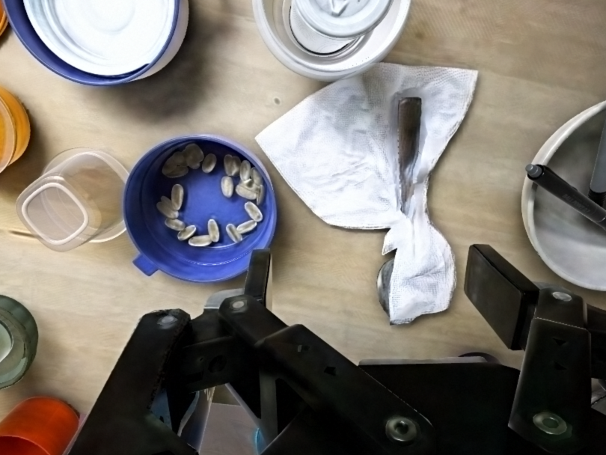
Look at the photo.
Input: What is the distance between the camera and the blue plastic cup seen at (156, 245)? A rough figure will do.
Output: 12 inches
Input: I want the one farther from the camera, the clear container seen at (78, 194) or the surface at (218, 369).
Output: the clear container seen at (78, 194)
Input: Depth ordering question: the white napkin seen at (363, 189) in front of the surface at (312, 406) relative to the camera? Answer yes or no.
Output: no
Input: Is the surface at (155, 427) nearer than 7 inches to the camera or not? Answer yes or no.
Output: yes
Input: Where along the depth axis is the surface at (363, 202), counting from the camera? A rough figure will do.
Output: 13 inches
